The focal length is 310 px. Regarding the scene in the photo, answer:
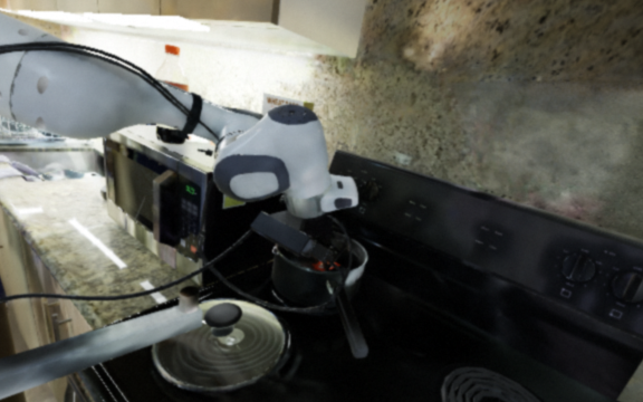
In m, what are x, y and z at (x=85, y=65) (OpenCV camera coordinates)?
(-0.268, -0.153, 0.388)

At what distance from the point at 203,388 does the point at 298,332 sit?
0.19m

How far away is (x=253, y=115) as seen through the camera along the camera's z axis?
55.5 cm

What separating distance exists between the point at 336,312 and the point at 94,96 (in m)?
0.52

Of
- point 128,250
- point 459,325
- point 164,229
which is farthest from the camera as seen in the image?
point 128,250

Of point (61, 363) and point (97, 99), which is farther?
point (97, 99)

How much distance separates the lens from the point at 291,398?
1.438 ft

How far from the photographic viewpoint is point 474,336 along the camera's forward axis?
631 millimetres

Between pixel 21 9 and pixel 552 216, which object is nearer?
pixel 552 216

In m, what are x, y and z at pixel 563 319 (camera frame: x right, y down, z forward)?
(0.454, 0.224, 0.547)

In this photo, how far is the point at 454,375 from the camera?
0.51 meters

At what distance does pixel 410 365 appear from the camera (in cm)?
52.8

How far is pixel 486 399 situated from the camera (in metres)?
0.48

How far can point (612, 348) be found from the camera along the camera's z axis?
50.5cm

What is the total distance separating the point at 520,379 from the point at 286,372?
1.399ft

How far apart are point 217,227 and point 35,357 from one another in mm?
451

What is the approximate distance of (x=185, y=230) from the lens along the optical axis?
711 millimetres
